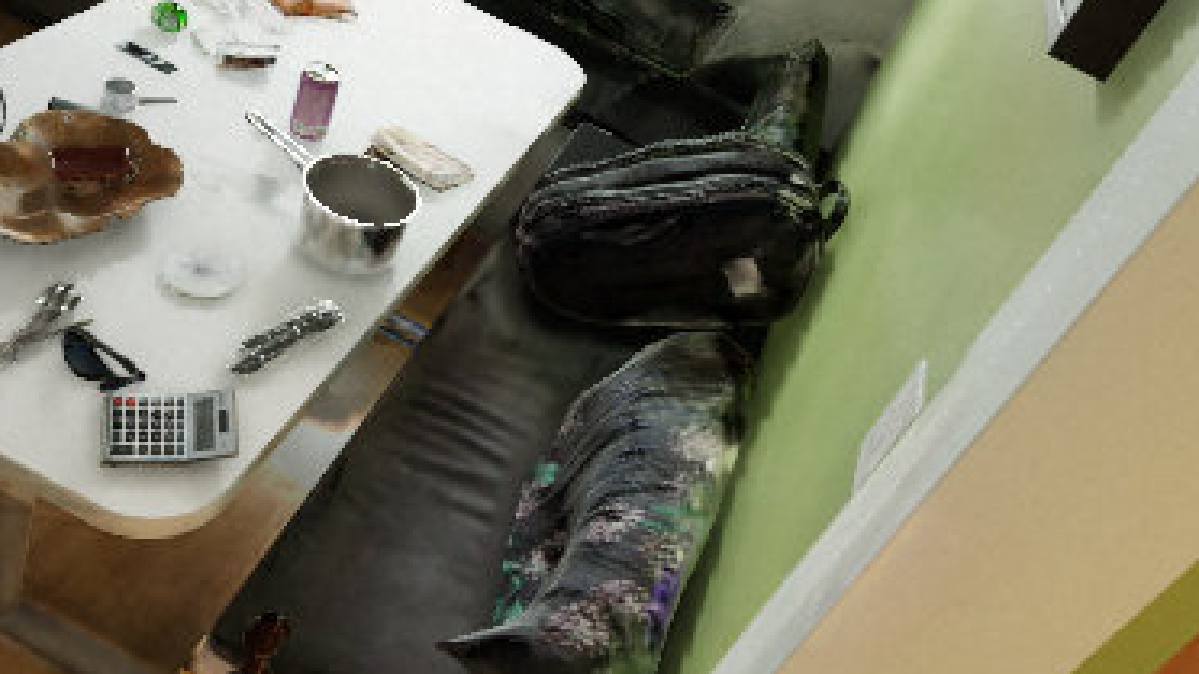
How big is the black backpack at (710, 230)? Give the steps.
True size: about 58.0 cm
Edges: (515, 230), (837, 230)
Size in the image = 837 - 515 = 322 px
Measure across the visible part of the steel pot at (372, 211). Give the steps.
True size: about 14.8 cm
Edges: (300, 245), (335, 154)
Size in the image = sqrt((335 - 300)^2 + (245 - 154)^2) = 97 px
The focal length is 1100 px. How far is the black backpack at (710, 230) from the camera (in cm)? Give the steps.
Depth = focal length * true size / size in the image = 1100 * 58.0 / 322 = 198.1 cm
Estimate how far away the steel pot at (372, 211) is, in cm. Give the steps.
Depth = focal length * true size / size in the image = 1100 * 14.8 / 97 = 167.8 cm
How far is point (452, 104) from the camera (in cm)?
210.3
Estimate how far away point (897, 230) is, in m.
1.50
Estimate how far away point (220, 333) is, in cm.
143.3
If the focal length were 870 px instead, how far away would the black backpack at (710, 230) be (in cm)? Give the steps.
Depth = focal length * true size / size in the image = 870 * 58.0 / 322 = 156.7 cm
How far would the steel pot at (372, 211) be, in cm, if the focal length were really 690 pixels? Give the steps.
Depth = focal length * true size / size in the image = 690 * 14.8 / 97 = 105.3 cm
